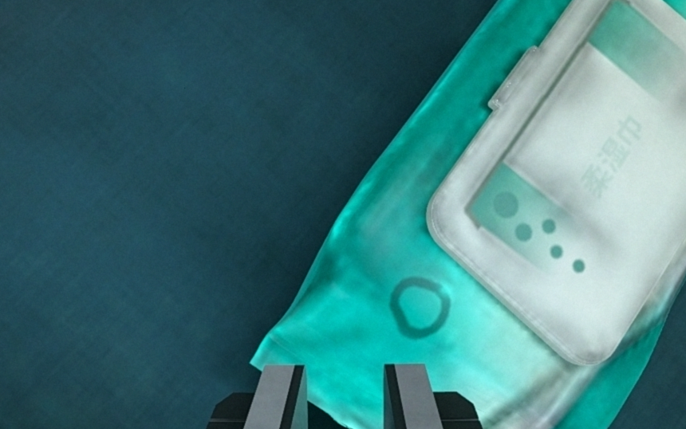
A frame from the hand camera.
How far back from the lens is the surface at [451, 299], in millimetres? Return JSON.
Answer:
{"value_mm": 247}
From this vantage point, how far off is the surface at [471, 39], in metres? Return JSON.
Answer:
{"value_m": 0.274}
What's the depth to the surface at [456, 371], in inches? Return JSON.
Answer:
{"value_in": 9.8}
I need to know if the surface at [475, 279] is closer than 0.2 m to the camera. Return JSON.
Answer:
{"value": false}
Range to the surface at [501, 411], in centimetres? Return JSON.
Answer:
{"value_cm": 25.4}
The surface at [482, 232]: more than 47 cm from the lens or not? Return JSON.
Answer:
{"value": false}
